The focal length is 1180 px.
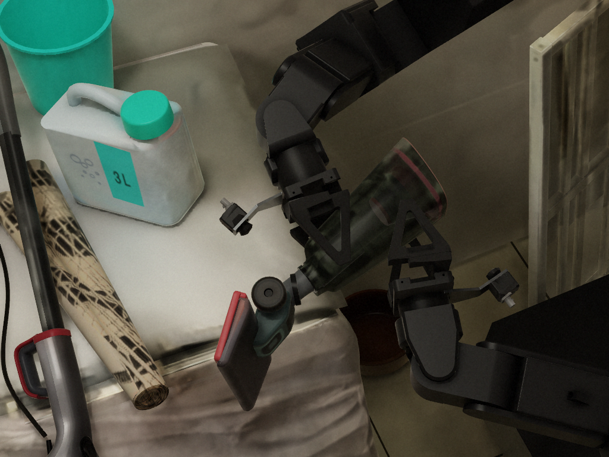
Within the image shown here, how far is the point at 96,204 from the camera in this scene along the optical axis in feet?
5.234

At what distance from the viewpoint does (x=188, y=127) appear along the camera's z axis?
1712mm

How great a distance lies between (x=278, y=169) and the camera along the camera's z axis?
1340 millimetres

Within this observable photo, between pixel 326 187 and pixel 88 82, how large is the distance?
19.63 inches

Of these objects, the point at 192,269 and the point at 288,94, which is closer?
the point at 288,94

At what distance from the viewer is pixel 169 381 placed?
1461 millimetres

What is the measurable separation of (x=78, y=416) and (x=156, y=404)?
0.300 ft

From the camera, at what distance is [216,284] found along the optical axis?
151.9 cm

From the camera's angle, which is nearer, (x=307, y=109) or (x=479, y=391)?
(x=479, y=391)

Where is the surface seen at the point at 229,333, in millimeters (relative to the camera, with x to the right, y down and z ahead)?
(-76, 106, 1200)

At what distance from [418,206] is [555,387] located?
242 millimetres

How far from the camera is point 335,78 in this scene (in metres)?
1.360

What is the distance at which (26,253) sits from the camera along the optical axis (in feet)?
4.725

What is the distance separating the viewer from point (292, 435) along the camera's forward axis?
61.40 inches

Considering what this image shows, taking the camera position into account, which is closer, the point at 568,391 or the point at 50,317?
the point at 568,391

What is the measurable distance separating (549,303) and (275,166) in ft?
3.439

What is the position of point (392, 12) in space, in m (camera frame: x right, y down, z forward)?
(0.117, -0.287, 1.577)
